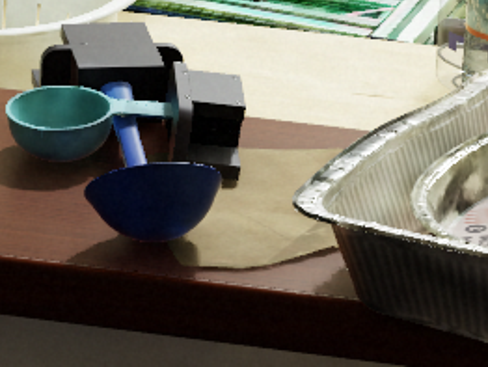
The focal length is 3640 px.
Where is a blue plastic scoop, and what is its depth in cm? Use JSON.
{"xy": [138, 205], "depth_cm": 226.8}
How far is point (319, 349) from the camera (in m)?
2.256
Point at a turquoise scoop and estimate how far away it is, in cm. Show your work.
Pixel: (71, 127)
Opposite edges: (9, 101), (241, 124)
Span in the image = sqrt((241 - 9)^2 + (124 - 101)^2) = 233 px
Real span: about 15.8 cm
Distance = focal length * real span / span in the image = 3640 * 15.8 / 233 = 246.8 cm
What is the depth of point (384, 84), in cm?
295.1
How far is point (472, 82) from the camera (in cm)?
242.8
